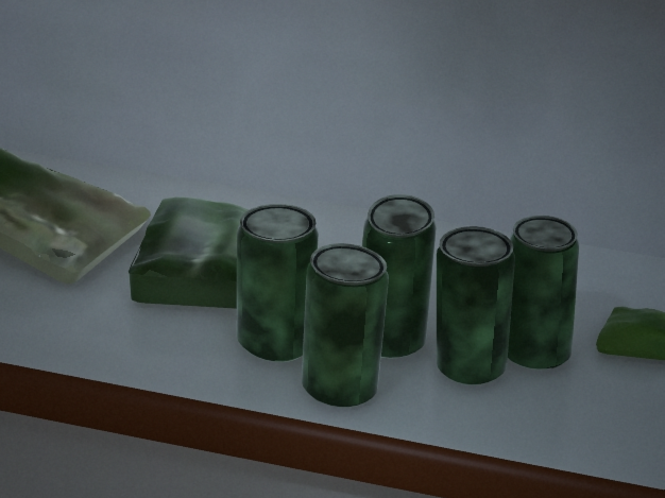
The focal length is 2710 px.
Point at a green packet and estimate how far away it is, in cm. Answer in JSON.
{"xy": [621, 330], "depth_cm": 214.5}
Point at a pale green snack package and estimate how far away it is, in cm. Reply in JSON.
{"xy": [84, 228], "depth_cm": 224.2}
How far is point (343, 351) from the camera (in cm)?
204.1
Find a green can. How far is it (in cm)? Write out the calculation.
Location: (362, 275)
Edge pixels: (335, 406), (350, 244)
Span in pixels = √((350 - 335)² + (406 - 244)²) = 163 px
True span ≈ 12.4 cm
Depth = focal length × true span / span in pixels = 2710 × 12.4 / 163 = 206.2 cm
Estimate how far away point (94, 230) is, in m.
2.246
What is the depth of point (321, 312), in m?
2.033
